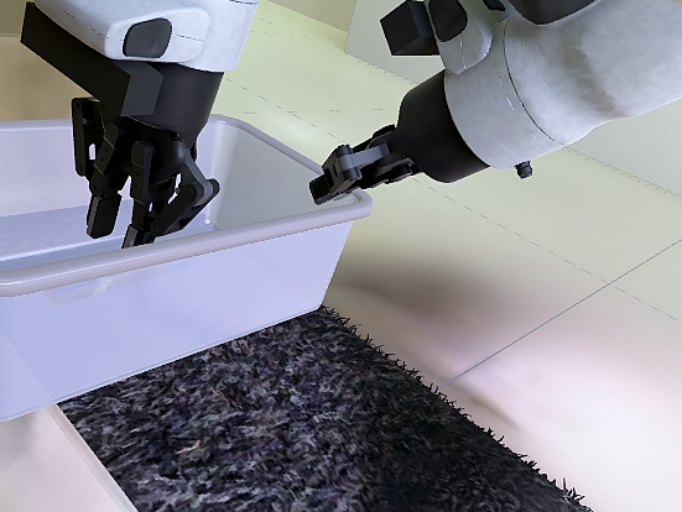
In three-dimensional space, how far apart are the spot at pixel <207, 468> and the spot at pixel <109, 146>?
252 millimetres
Could you estimate how far the spot at pixel <373, 442> is from the camera?
533 millimetres
Which object lies further away from the lens, the spot at pixel <516, 0> or the spot at pixel <166, 174>?
the spot at pixel <166, 174>
Which is closer: the spot at pixel <421, 29>, the spot at pixel <207, 468>?
the spot at pixel <421, 29>
How far does the spot at pixel <605, 134> lie from the point of view of this shot?
1757 millimetres
What's the distance to the spot at pixel <109, 146> from the camera position?
442 millimetres
